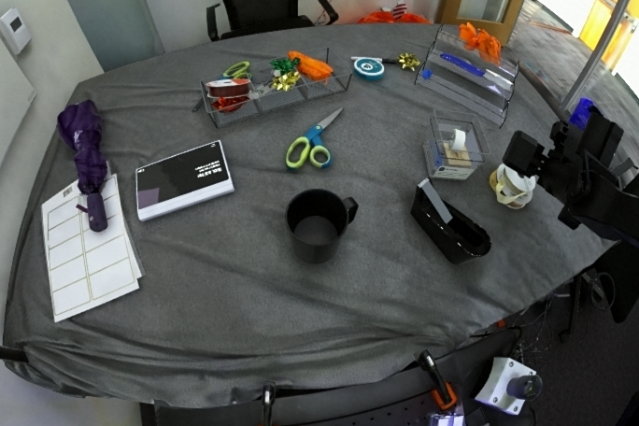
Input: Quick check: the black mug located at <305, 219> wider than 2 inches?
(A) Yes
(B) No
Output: (A) Yes
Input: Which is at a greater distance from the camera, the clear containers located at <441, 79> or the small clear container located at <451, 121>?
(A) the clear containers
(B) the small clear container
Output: (A) the clear containers
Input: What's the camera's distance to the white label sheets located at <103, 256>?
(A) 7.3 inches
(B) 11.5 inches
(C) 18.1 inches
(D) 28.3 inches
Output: (C) 18.1 inches
